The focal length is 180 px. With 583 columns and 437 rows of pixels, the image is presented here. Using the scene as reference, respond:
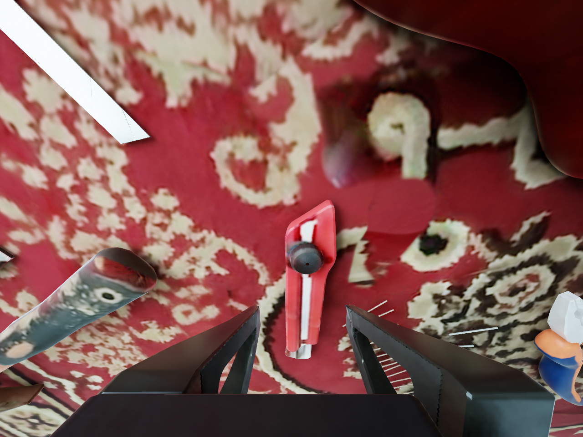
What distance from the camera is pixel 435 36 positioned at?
0.251 feet

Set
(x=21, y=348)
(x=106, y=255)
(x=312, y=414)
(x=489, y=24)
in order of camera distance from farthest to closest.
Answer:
(x=21, y=348), (x=106, y=255), (x=489, y=24), (x=312, y=414)

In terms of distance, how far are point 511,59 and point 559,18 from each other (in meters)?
0.024

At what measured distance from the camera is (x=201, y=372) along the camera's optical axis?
4.3 cm

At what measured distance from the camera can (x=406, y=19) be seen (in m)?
0.071

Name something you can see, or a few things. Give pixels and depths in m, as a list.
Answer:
- red utility knife (306, 260): 0.106 m
- flat metal strip (50, 58): 0.081 m

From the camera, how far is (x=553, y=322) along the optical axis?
0.140 m

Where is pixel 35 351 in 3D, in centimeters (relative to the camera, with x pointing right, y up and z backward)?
(-18.8, -9.8, -13.2)

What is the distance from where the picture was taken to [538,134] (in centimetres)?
9.3

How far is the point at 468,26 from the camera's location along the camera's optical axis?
68mm

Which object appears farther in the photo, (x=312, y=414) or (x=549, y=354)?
(x=549, y=354)

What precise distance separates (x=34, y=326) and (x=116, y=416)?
175 mm

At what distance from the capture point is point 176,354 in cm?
5.0

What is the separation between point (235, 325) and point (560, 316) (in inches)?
9.03

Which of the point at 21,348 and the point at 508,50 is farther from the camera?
the point at 21,348

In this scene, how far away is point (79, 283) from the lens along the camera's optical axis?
109 mm

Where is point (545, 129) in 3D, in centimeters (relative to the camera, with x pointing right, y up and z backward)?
(12.5, 4.4, -8.8)

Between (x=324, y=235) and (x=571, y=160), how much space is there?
125 mm
